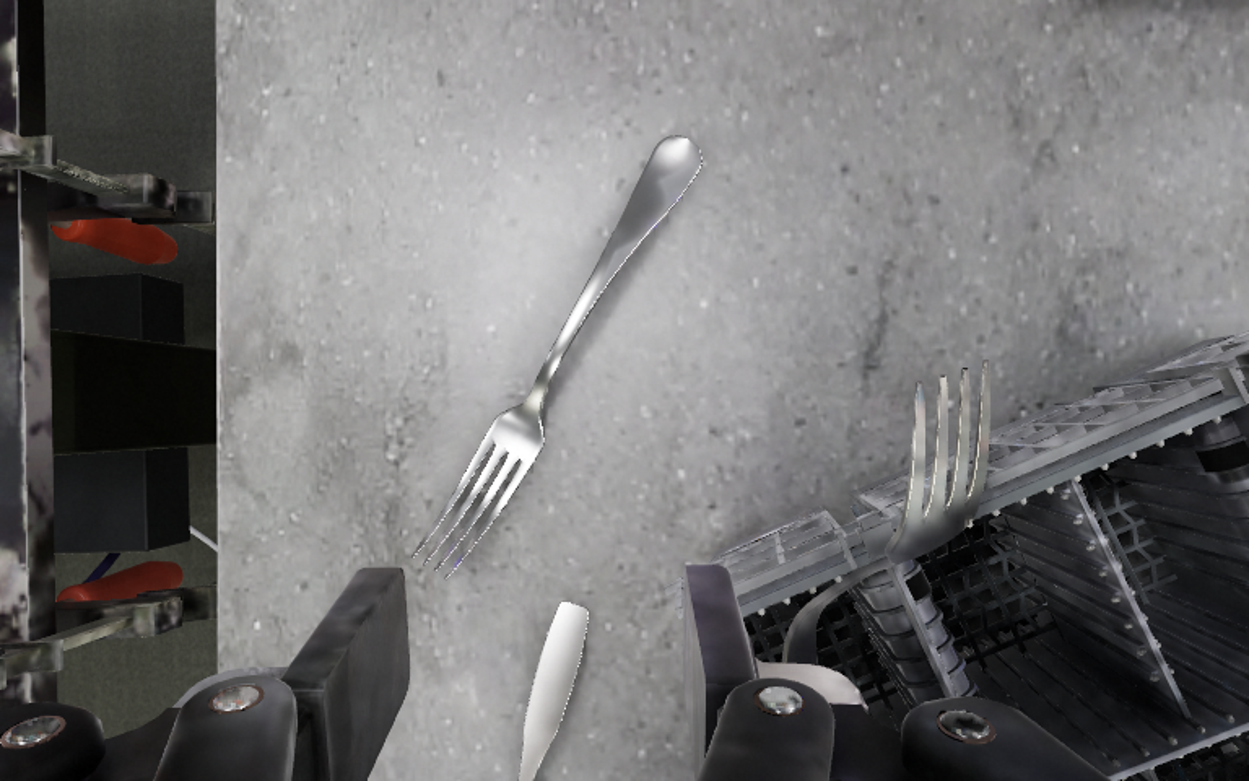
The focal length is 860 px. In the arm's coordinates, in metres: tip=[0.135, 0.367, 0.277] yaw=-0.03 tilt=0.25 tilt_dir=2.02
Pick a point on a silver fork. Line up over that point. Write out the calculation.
Silver fork: pixel (927, 527)
Where the gripper would land: (652, 499)
Error right in the picture: about 0.073 m
Error up in the picture: about 0.009 m (as if seen from straight overhead; perspective puts the point's pixel below the landing spot)
Picture right, in the arm's axes = (cos(yaw), sin(yaw)) = (cos(-0.03), sin(-0.03)) = (1.000, -0.030)
Picture up, in the arm's axes = (-sin(yaw), cos(yaw)) = (0.030, 1.000)
Move = error right * picture right + error up * picture up = 0.073 * (1.000, -0.030) + 0.009 * (0.030, 1.000) = (0.073, 0.007) m
Target = tip + move = (0.135, 0.367) + (0.073, 0.007) = (0.208, 0.374) m
Distance to move = sqrt(0.073^2 + 0.007^2) = 0.073 m
Lined up before moving (within 0.02 m)? 0.073 >= 0.02, so no
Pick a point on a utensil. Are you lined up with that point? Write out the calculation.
Utensil: pixel (506, 428)
Where the gripper would land: (652, 499)
Error right in the picture: about -0.059 m
Error up in the picture: about 0.028 m
Picture right, in the arm's axes = (cos(yaw), sin(yaw)) = (cos(-0.03), sin(-0.03)) = (1.000, -0.030)
Picture up, in the arm's axes = (-sin(yaw), cos(yaw)) = (0.030, 1.000)
Move = error right * picture right + error up * picture up = -0.059 * (1.000, -0.030) + 0.028 * (0.030, 1.000) = (-0.058, 0.030) m
Target = tip + move = (0.135, 0.367) + (-0.058, 0.030) = (0.077, 0.397) m
Distance to move = sqrt((-0.058)^2 + 0.030^2) = 0.065 m
Lined up (within 0.02 m)? 0.065 >= 0.02, so no
